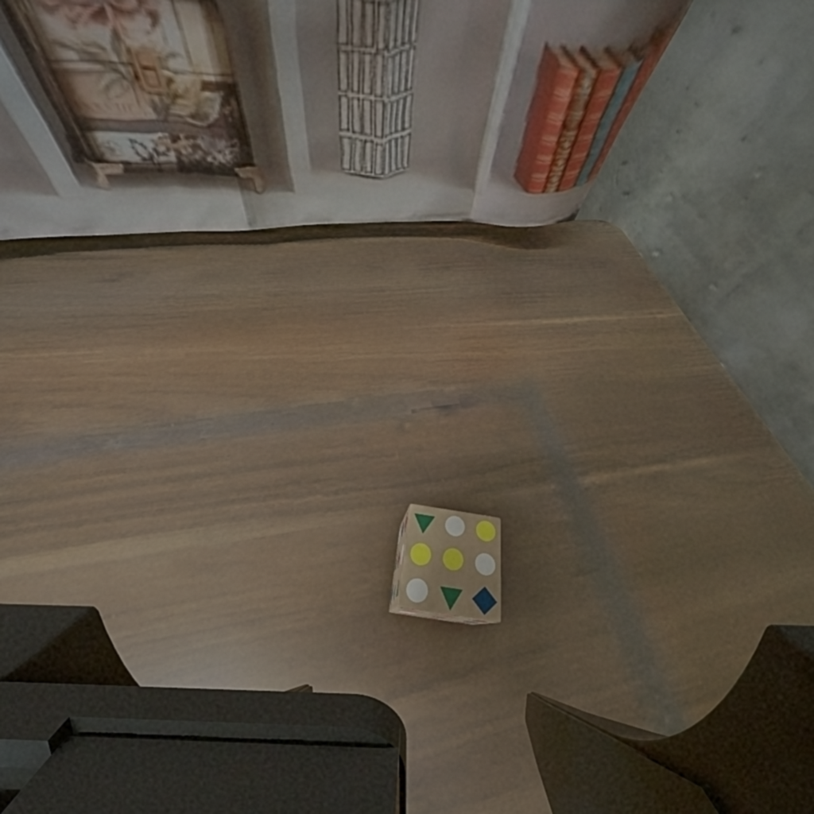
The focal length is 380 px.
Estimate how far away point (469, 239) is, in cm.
46.0
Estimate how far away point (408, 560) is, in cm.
21.4
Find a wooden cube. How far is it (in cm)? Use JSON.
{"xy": [432, 565], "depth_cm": 21.4}
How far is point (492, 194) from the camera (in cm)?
38.9
